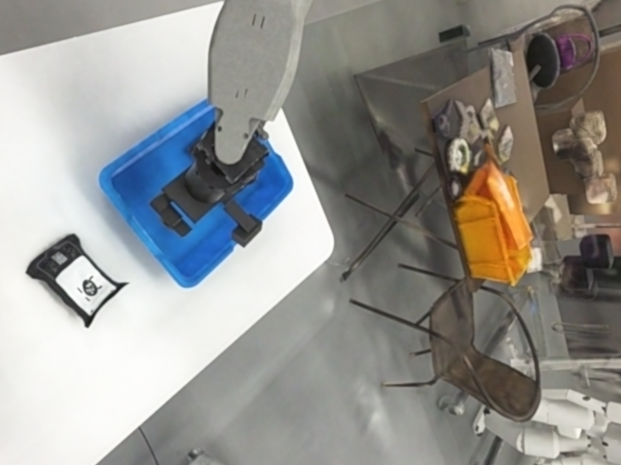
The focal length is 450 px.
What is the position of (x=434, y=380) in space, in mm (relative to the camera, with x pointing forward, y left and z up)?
(2138, -583, -699)

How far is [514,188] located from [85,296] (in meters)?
1.377

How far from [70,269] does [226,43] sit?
1.364 feet

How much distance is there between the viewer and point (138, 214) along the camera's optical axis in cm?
77.4

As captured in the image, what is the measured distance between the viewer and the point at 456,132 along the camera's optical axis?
1.586 meters

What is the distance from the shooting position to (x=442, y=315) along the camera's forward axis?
212.0 centimetres

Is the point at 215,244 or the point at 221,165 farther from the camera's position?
the point at 215,244

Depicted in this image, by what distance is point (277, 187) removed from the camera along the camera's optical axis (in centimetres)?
93.0

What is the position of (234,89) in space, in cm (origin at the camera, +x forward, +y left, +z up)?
(48.6, 8.2, 15.3)

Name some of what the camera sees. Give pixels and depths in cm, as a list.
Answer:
- black white packet (74,291): 67.2 cm
- white oval ring (451,154): 150.7 cm
- orange bin (486,215): 147.6 cm
- chair (502,388): 214.2 cm

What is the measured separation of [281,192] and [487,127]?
1.156m

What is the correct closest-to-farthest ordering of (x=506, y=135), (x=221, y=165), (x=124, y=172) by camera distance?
(x=221, y=165) → (x=124, y=172) → (x=506, y=135)

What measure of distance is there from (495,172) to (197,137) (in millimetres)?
1001

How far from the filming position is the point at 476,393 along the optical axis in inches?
81.93

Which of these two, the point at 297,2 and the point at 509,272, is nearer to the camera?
the point at 297,2

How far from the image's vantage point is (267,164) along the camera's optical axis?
91.6 cm

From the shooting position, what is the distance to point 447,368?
7.191ft

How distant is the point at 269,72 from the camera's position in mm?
482
